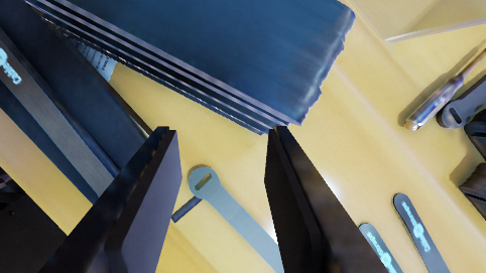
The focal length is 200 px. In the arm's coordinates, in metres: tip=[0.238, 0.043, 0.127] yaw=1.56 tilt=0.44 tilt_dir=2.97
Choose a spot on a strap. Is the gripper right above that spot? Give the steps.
Strap: pixel (240, 224)
Spot straight below the gripper: (216, 130)
Offset right in the picture ≈ 0.023 m
Offset up in the picture ≈ -0.089 m
Picture right, in the arm's axes = (cos(yaw), sin(yaw)) = (cos(1.56), sin(1.56)) = (0.011, 1.000)
Picture up, in the arm's axes = (-sin(yaw), cos(yaw)) = (-1.000, 0.011)
Move = offset right × picture right + offset up × picture up = 0.023 × (0.011, 1.000) + (-0.089) × (-1.000, 0.011) = (0.089, 0.022) m
Goal = tip + move = (0.238, 0.043) + (0.089, 0.022) = (0.327, 0.065) m
Length of the move = √(0.089² + 0.022²) = 0.092 m
Lined up (within 0.02 m)? 0.092 ≥ 0.02, so no
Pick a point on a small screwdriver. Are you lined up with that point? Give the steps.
Small screwdriver: pixel (414, 119)
Spot straight below the gripper: (216, 130)
Offset right in the picture ≈ 0.196 m
Offset up in the picture ≈ 0.011 m
Picture right, in the arm's axes = (cos(yaw), sin(yaw)) = (cos(1.56), sin(1.56)) = (0.011, 1.000)
Picture up, in the arm's axes = (-sin(yaw), cos(yaw)) = (-1.000, 0.011)
Move = offset right × picture right + offset up × picture up = 0.196 × (0.011, 1.000) + 0.011 × (-1.000, 0.011) = (-0.009, 0.196) m
Goal = tip + move = (0.238, 0.043) + (-0.009, 0.196) = (0.229, 0.239) m
Length of the move = √((-0.009)² + 0.196²) = 0.196 m
Lined up (within 0.02 m)? 0.196 ≥ 0.02, so no
